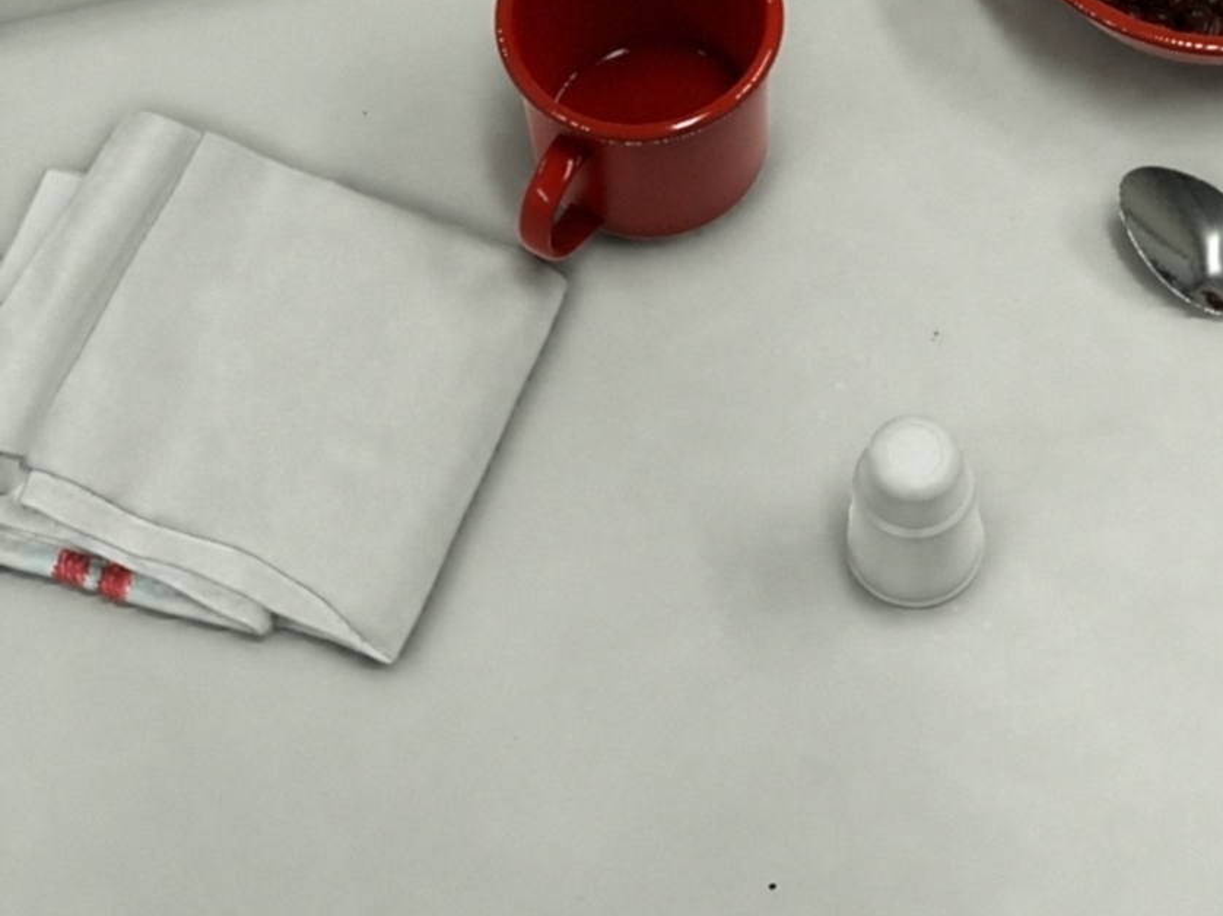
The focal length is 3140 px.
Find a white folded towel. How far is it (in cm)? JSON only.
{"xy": [247, 293], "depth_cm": 103.6}
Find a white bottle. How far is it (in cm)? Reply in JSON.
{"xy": [892, 540], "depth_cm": 94.9}
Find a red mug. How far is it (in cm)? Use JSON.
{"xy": [606, 127], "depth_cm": 97.9}
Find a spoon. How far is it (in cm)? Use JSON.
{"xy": [1171, 222], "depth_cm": 103.5}
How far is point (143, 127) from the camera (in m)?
1.061
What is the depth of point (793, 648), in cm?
98.2
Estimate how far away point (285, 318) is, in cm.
103.1
